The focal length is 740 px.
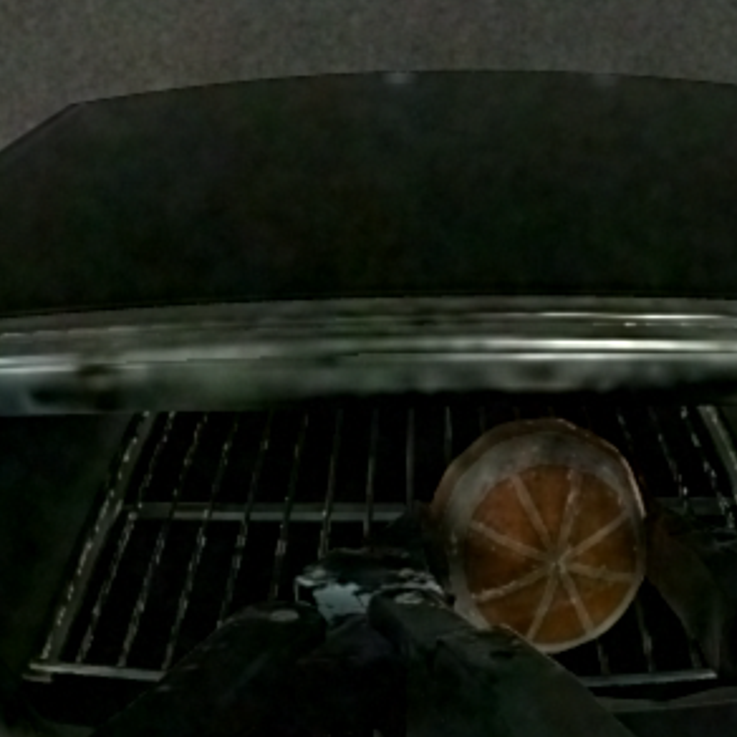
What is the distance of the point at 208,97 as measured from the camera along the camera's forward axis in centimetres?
28.0

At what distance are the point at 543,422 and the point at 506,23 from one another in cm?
35.0

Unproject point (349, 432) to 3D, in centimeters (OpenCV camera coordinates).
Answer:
(-0.9, 3.1, 35.3)

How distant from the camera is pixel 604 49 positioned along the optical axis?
1.438 feet

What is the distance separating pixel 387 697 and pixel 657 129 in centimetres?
19.1

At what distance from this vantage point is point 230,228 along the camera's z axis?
157mm

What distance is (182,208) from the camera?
0.170m

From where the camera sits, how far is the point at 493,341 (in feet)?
0.363

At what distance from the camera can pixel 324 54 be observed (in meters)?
0.447

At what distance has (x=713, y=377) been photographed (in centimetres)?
10.8

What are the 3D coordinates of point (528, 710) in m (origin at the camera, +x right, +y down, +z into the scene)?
(0.016, 0.033, 0.065)

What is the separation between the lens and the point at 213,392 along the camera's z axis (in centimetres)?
11.4

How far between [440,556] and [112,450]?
0.672 feet

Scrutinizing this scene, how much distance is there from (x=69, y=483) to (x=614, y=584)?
0.200 m

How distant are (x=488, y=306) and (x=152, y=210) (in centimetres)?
9.2

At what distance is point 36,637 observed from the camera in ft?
0.741

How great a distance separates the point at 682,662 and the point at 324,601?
17.6 cm

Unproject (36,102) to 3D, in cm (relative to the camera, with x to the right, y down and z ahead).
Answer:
(-22.8, -19.0, 45.9)
